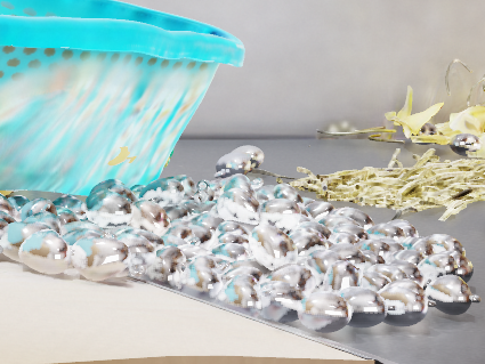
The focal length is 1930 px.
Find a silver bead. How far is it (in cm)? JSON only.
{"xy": [333, 307], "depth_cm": 56.1}
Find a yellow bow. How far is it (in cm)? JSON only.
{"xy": [419, 120], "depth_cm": 103.8}
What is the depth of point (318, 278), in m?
0.60
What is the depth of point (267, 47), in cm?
99.8
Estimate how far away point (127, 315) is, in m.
0.52
